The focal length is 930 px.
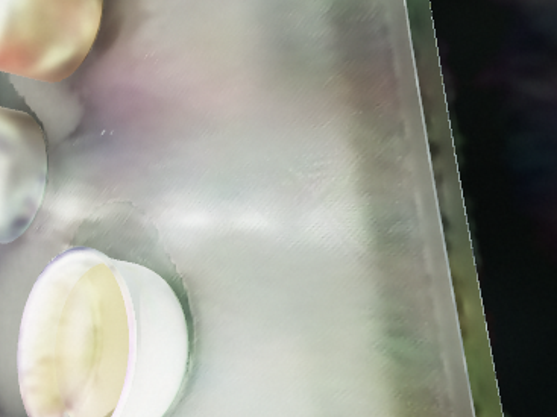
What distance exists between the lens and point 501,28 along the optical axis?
1.319ft

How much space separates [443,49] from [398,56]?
0.132ft

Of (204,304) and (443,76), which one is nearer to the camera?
(443,76)

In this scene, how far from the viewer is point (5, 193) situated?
650 mm

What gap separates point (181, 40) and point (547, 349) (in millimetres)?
318

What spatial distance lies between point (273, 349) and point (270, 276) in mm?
39

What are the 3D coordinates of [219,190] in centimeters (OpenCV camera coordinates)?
(-3.4, -1.0, 54.2)

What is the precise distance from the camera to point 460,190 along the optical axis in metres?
0.414

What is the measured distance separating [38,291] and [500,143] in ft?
0.994

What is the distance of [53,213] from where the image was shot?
66.4 cm

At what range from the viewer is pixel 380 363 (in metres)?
0.444

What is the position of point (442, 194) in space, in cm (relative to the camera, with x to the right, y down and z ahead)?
(7.5, -0.6, 42.1)

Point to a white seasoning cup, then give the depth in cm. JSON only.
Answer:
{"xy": [135, 352], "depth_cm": 49.0}

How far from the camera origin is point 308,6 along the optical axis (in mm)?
508

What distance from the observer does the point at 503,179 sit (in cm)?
39.2

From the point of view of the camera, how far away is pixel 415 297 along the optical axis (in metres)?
0.434

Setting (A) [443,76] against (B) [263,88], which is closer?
(A) [443,76]
